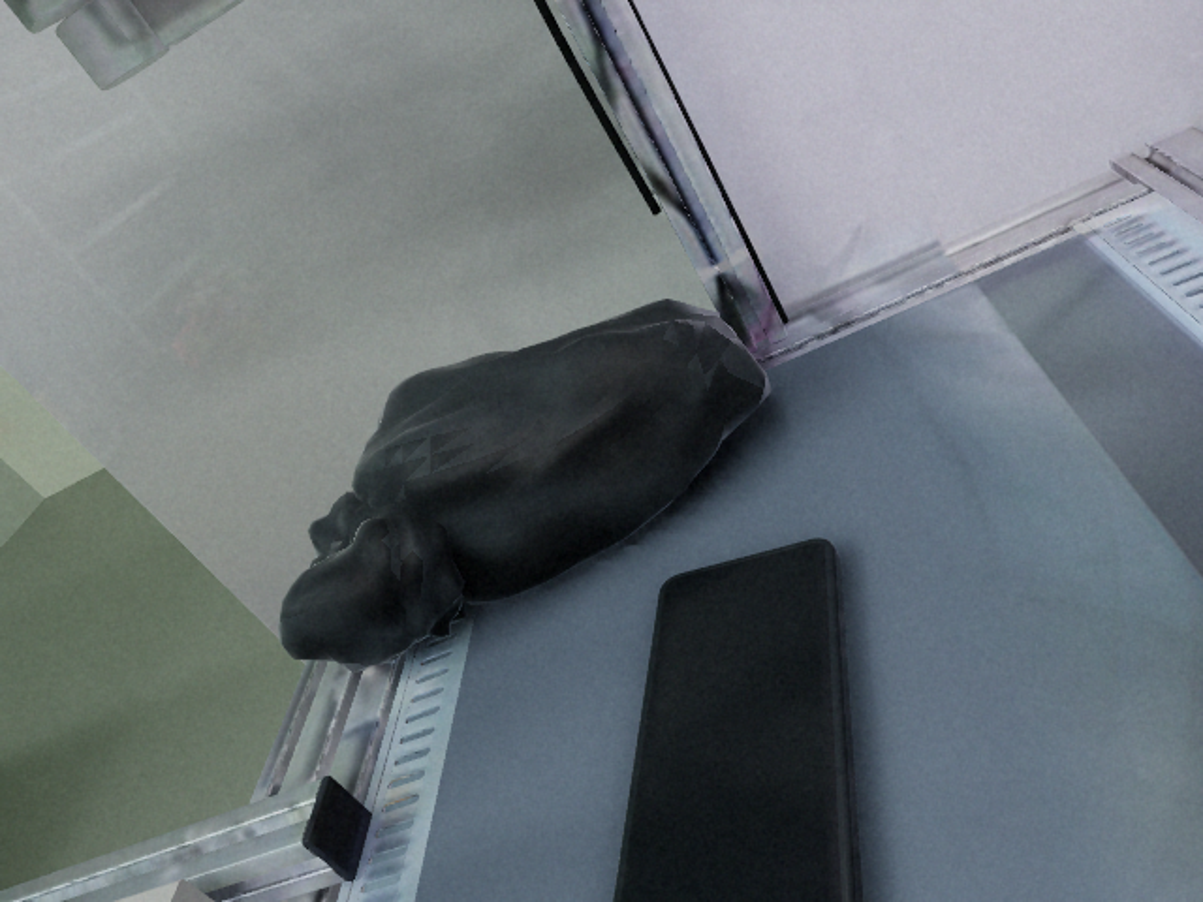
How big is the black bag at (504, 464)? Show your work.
Real size ≈ 23.7 cm
Edges: (299, 575), (738, 339)
Size in pixels = √((738 − 299)² + (575 − 339)²) = 498 px
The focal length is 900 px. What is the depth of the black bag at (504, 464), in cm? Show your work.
Distance from the camera = focal length × real size / size in pixels = 900 × 23.7 / 498 = 42.8 cm
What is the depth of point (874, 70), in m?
0.480
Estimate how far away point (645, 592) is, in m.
0.407
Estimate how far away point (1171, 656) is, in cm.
26.6
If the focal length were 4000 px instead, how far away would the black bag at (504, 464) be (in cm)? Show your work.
Distance from the camera = focal length × real size / size in pixels = 4000 × 23.7 / 498 = 190.4 cm
